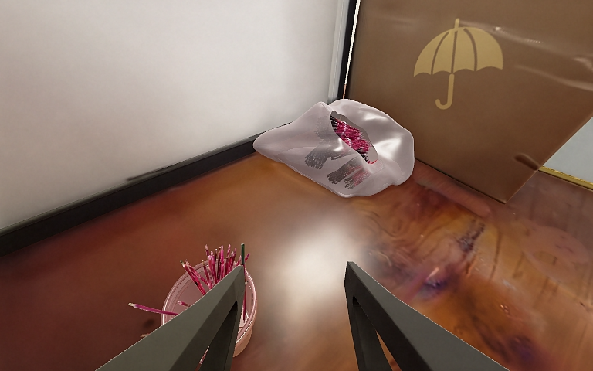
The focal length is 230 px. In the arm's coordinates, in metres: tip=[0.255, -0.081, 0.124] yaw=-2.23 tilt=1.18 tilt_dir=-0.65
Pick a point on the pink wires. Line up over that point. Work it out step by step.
Pink wires: pixel (195, 273)
Going straight down, the gripper lands at: (293, 344)
Error right in the image ≈ -0.073 m
Error up in the image ≈ 0.026 m
Image right, in the arm's axes = (cos(yaw), sin(yaw)) = (cos(-2.23), sin(-2.23)) = (-0.612, -0.790)
Image up, in the arm's axes = (-sin(yaw), cos(yaw)) = (0.790, -0.612)
Move = error right · image right + error up · image up = -0.073 · (-0.612, -0.790) + 0.026 · (0.790, -0.612) = (0.065, 0.042) m
New position = tip + move = (0.255, -0.081) + (0.065, 0.042) = (0.320, -0.039) m
Length of the move = √(0.065² + 0.042²) = 0.077 m
Lined up before the move (within 0.02 m)? 0.077 ≥ 0.02, so no
